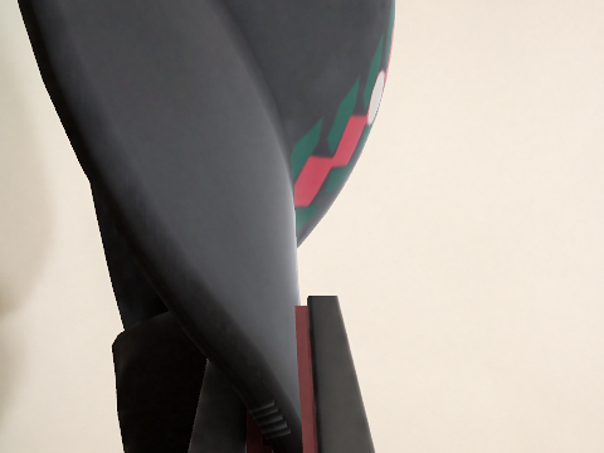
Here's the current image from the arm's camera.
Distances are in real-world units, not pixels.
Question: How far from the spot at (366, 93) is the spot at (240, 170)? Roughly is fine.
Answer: 3 in

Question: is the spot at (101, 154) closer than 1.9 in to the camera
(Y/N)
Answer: N

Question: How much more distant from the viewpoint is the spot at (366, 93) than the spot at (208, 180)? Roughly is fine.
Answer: 3 in

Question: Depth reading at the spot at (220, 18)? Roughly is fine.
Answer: 6 in

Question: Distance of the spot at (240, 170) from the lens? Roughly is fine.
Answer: 5 in

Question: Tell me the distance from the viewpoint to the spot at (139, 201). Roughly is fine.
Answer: 3 in

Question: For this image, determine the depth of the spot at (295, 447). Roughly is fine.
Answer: 4 in

